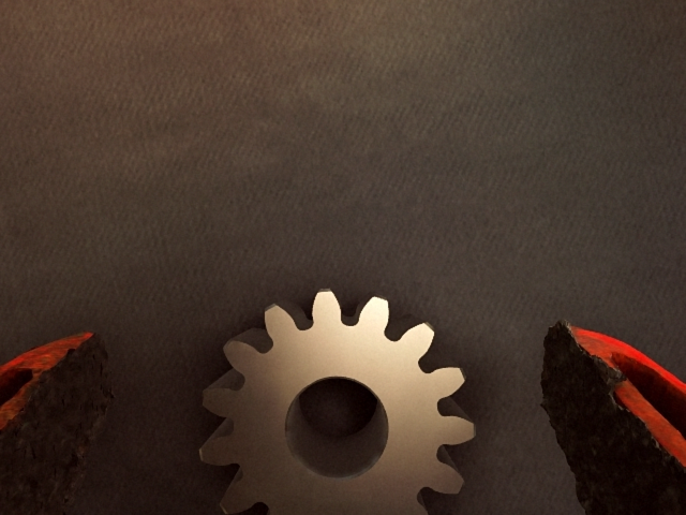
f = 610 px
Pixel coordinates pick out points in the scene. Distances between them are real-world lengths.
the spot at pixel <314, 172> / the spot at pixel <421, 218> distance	0.02m
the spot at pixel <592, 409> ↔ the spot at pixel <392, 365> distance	0.03m
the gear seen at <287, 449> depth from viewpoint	0.09m
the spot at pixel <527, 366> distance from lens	0.12m
